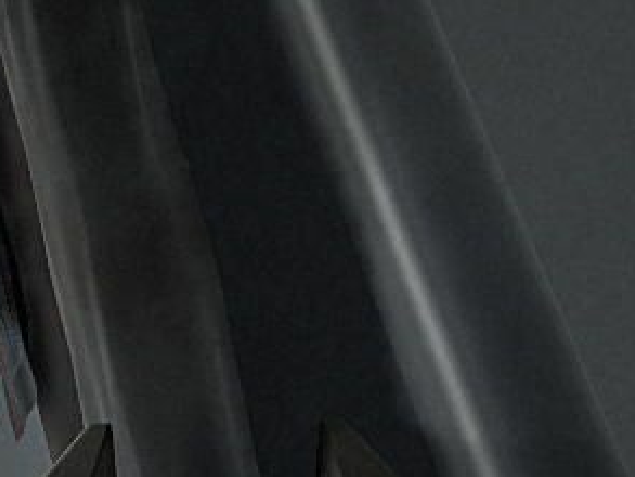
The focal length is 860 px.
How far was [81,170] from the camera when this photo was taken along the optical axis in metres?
0.133

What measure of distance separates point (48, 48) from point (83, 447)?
6.7 centimetres

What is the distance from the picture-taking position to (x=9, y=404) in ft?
1.879

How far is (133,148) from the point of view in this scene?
0.118 meters

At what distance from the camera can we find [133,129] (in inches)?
4.60

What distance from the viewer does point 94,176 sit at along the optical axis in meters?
0.130

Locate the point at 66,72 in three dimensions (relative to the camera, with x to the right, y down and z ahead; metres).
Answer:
(-0.040, -0.026, 0.131)

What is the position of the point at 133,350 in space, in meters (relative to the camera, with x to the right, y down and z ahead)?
(-0.028, 0.017, 0.129)

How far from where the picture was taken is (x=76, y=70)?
129mm

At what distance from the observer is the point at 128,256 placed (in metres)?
0.125

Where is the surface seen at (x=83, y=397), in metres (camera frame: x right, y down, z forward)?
(-0.058, 0.039, 0.206)

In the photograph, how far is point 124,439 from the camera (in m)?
0.144

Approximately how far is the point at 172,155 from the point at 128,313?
0.038 meters

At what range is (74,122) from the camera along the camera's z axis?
0.132 meters
